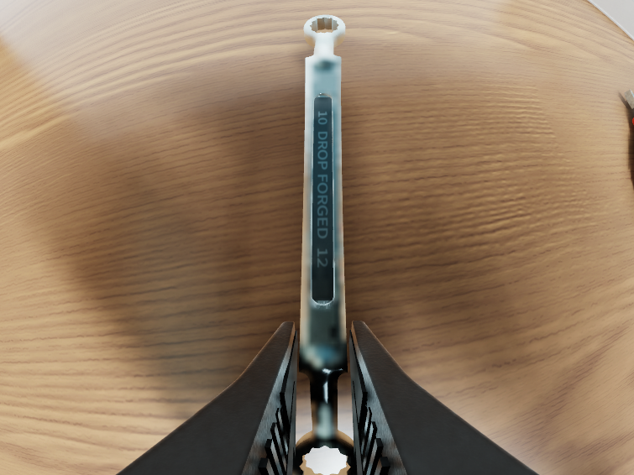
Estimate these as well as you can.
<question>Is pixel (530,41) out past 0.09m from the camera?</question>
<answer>yep</answer>
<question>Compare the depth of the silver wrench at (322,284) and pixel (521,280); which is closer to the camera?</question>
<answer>the silver wrench at (322,284)</answer>
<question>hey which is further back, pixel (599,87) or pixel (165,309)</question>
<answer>pixel (599,87)</answer>
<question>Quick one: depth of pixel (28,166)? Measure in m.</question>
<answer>0.149m</answer>
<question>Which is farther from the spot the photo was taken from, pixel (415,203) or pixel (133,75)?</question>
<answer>pixel (133,75)</answer>
